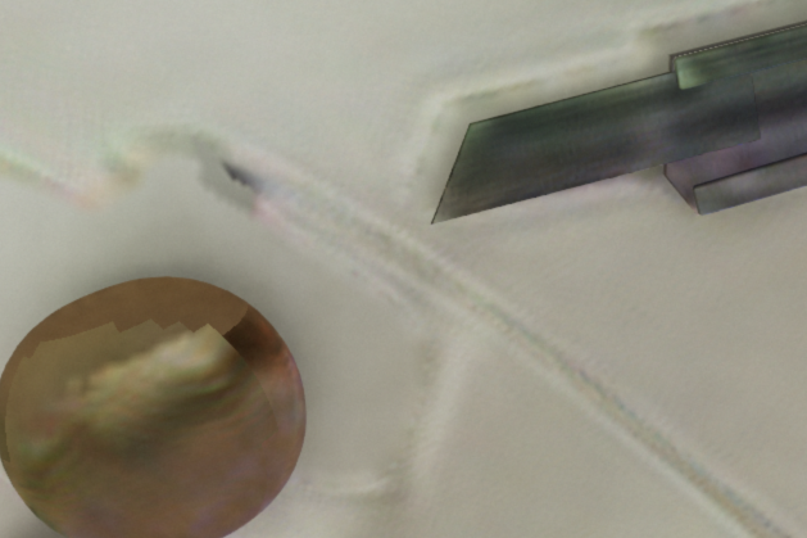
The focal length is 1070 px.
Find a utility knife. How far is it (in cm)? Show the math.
Location: (769, 85)
Endpoints: (672, 53), (712, 213)
Apparent size = √((712 - 672)² + (213 - 53)²) = 165 px
True size ≈ 3.1 cm
Distance from the camera = focal length · true size / apparent size = 1070 · 3.1 / 165 = 20.1 cm
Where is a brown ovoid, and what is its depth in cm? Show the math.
Location: (140, 459)
Endpoints: (13, 486), (288, 348)
Apparent size = √((288 - 13)² + (486 - 348)²) = 308 px
True size ≈ 5.7 cm
Distance from the camera = focal length · true size / apparent size = 1070 · 5.7 / 308 = 19.8 cm
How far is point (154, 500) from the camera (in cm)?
19.0
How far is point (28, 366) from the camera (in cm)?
19.4
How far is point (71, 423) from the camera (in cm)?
18.8
